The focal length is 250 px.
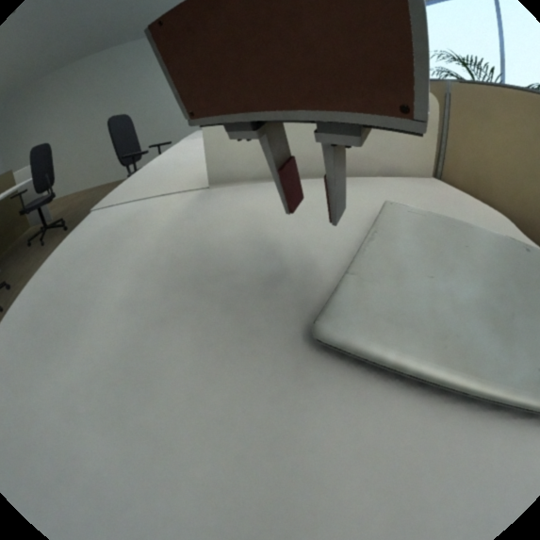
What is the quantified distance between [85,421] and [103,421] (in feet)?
0.046

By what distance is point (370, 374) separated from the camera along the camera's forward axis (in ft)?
0.424

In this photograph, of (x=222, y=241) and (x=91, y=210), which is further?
(x=91, y=210)

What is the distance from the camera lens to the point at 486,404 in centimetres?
9.4

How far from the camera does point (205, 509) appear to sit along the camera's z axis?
72 millimetres

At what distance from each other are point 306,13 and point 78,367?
240 millimetres

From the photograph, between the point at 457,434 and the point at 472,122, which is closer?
the point at 457,434

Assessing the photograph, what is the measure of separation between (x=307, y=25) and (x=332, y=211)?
0.397 feet

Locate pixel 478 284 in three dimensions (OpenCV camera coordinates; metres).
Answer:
(0.173, 0.014, 0.153)

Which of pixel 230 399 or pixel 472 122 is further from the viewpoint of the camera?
pixel 472 122

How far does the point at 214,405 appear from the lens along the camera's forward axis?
119 mm

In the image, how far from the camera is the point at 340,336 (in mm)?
135

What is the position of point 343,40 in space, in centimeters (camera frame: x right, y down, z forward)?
(2.8, -8.8, 6.2)

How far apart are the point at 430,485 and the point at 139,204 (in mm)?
504

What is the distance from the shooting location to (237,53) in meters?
0.086

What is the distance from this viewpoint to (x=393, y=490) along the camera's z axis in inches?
2.85

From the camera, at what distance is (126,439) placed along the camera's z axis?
9.6 centimetres
